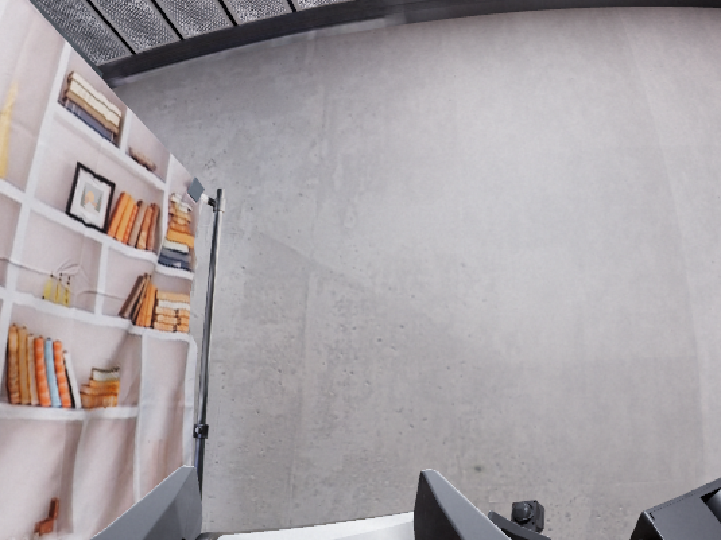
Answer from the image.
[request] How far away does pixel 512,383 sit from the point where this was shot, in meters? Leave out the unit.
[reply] 1.11
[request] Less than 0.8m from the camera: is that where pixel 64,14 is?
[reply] Nope.
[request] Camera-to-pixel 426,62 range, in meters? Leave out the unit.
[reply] 1.50
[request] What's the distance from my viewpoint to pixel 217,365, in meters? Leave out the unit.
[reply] 1.30
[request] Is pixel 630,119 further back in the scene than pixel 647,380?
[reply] Yep.
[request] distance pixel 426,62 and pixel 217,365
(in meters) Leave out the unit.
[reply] 1.00
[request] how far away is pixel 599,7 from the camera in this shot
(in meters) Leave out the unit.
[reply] 1.43
